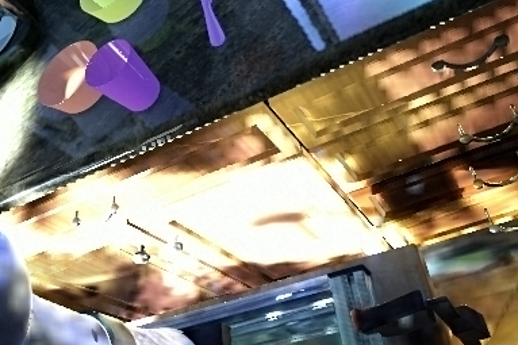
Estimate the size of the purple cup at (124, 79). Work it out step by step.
Physical size ≈ 10.4 cm
Endpoints: (96, 51), (150, 105)
Size in pixels = √((150 − 96)² + (105 − 51)²) = 76 px
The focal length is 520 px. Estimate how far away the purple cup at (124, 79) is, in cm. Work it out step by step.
Distance = focal length × physical size / size in pixels = 520 × 10.4 / 76 = 71.2 cm
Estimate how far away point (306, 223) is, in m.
1.028
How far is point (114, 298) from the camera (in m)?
1.248
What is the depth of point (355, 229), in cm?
107.3
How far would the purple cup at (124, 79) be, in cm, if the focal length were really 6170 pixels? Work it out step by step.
Distance = focal length × physical size / size in pixels = 6170 × 10.4 / 76 = 844.3 cm
